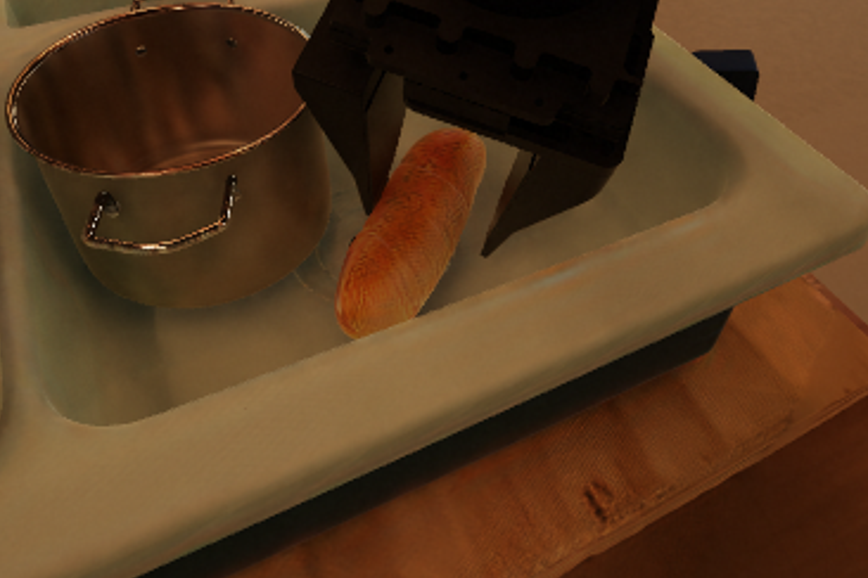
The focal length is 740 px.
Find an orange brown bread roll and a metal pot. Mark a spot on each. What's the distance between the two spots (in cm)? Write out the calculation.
Orange brown bread roll: at (430, 228), depth ≈ 24.9 cm
Metal pot: at (212, 178), depth ≈ 21.6 cm
Difference across the image ≈ 6.4 cm
Depth difference = 24.9 - 21.6 = 3.3 cm
Distance = √(difference across the image² + depth difference²) = √(6.4² + 3.3²) = 7.2 cm
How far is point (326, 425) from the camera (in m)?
0.160
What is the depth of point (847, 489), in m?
0.249
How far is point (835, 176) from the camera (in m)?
0.223
